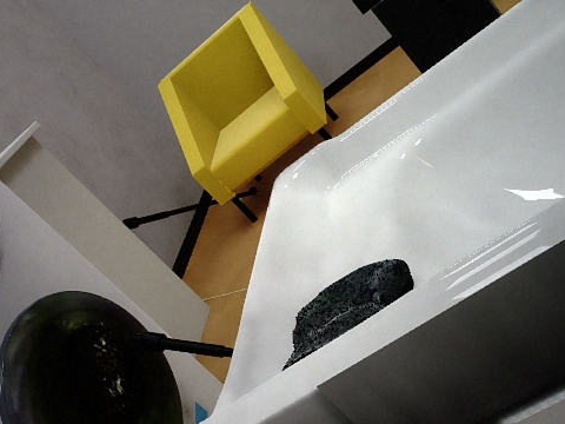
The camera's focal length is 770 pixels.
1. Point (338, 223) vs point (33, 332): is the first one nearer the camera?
yes
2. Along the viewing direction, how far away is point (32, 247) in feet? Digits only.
6.2
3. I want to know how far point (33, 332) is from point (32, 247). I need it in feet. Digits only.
0.8
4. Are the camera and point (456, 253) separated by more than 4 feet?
no
